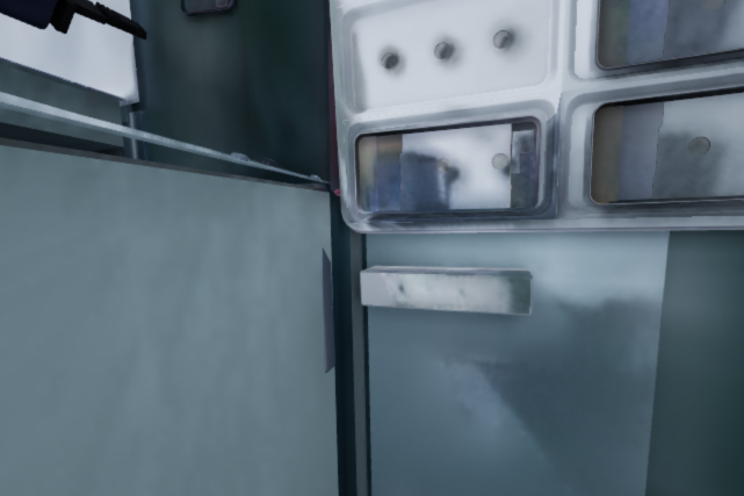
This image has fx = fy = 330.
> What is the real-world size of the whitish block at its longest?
6.2 in
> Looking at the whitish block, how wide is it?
1.6 in
